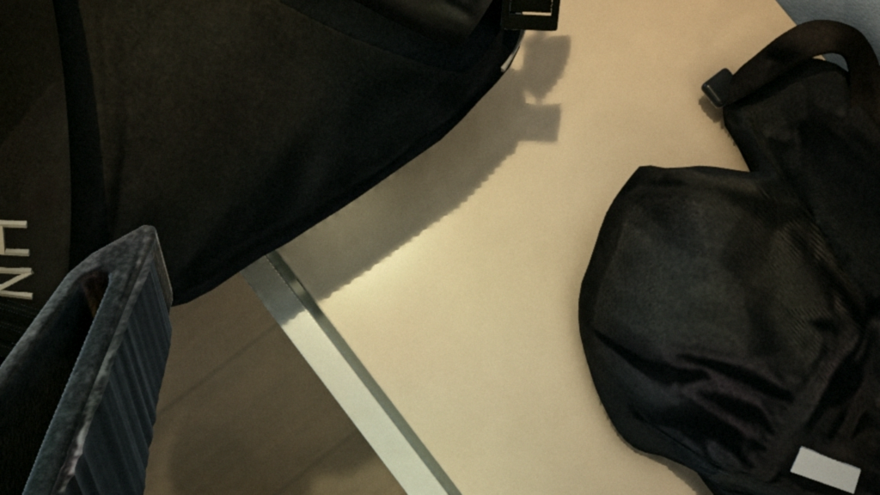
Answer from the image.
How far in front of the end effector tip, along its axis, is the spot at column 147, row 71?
Roughly 29.9 cm
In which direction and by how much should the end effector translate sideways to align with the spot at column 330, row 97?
5.4 cm left
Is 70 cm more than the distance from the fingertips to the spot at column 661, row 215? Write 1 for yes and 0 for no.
1
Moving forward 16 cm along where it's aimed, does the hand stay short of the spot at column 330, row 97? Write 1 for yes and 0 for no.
1
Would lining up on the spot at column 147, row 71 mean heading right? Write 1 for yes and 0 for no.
0
